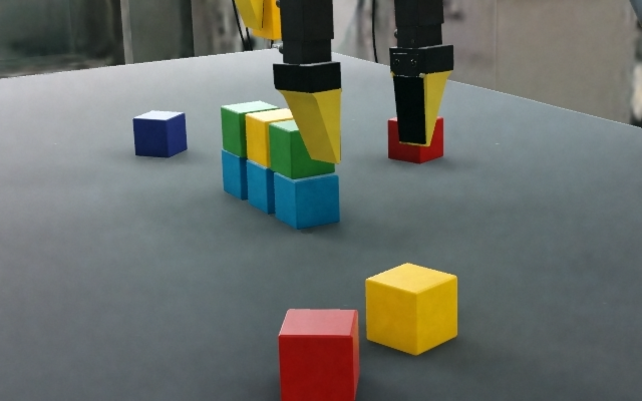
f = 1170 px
What is the true 3D distance from the red cube near column 320, row 374 to the spot at column 448, row 307?
1: 18.4 centimeters
2: 8.5 centimeters
2
Give me the range from the camera to the yellow cube near column 421, row 309.
1: 84.6 centimeters
2: 138.6 centimeters
3: 51.6 centimeters
3
please estimate depth for the red cube near column 320, row 374
1: 47.2 centimeters
2: 187.7 centimeters
3: 74.8 centimeters
4: 118.5 centimeters
1
